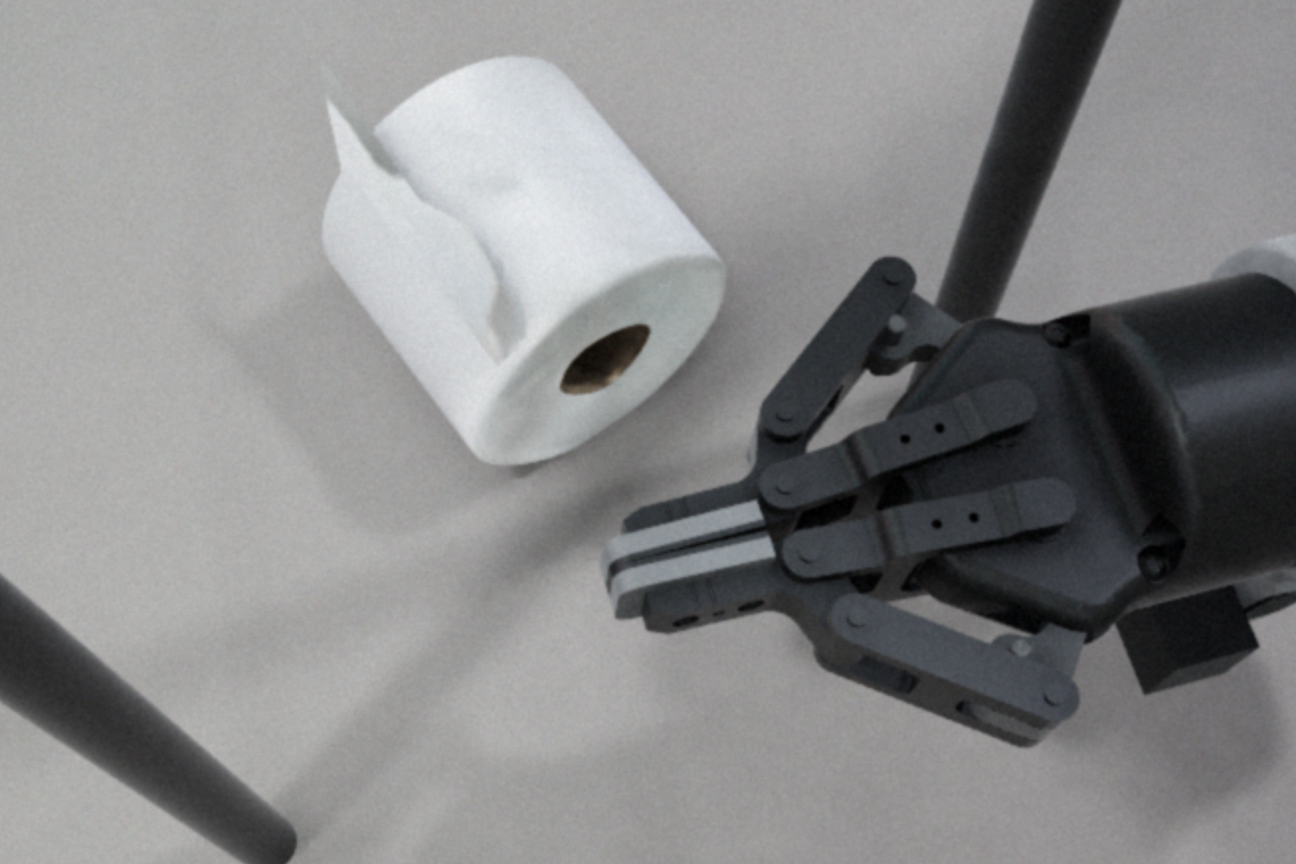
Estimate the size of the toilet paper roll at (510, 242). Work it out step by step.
True size ~ 14.9 cm
Edges: (404, 101), (635, 407)
Size in the image = sqrt((635 - 404)**2 + (407 - 101)**2) = 383 px
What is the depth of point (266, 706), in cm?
63.6
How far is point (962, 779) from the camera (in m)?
0.623
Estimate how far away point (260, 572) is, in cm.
65.4
